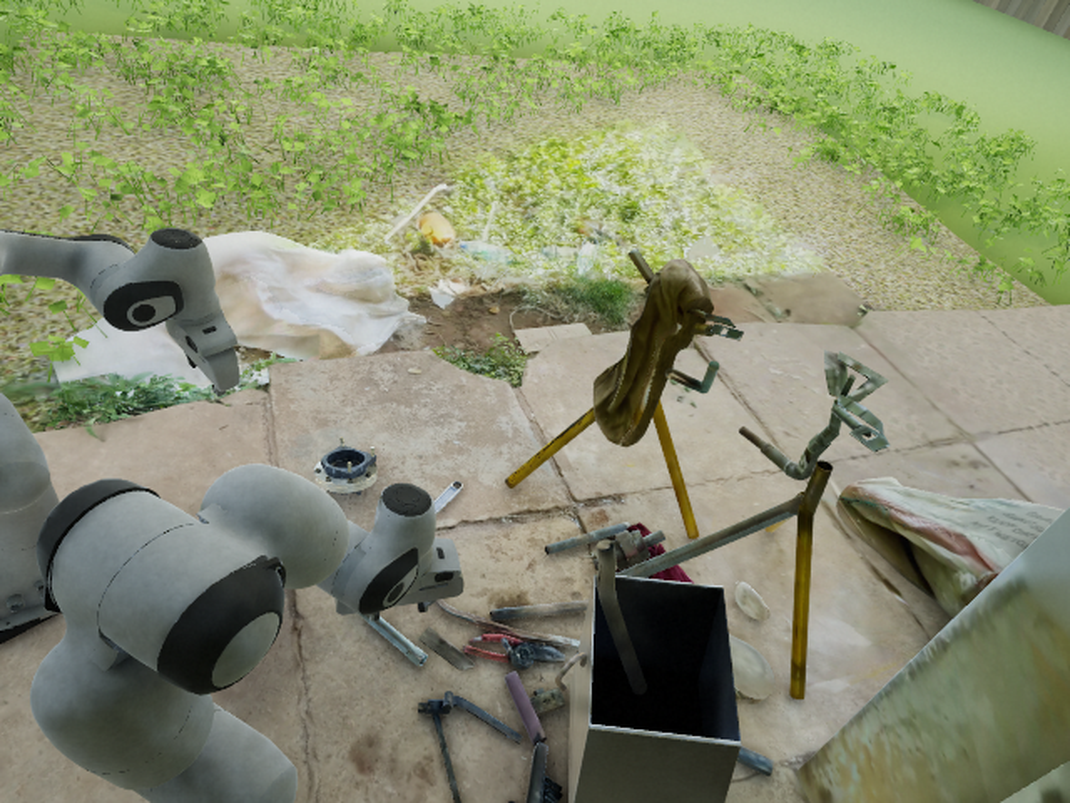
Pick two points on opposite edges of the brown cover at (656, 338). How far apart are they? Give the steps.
Physical span: about 38.4 cm
Edge pixels: (603, 435), (695, 270)
Apparent span = sqrt((695 - 603)^2 + (435 - 270)^2) = 189 px
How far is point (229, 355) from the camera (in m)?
1.185
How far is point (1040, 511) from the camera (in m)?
1.600
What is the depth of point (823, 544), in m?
1.661
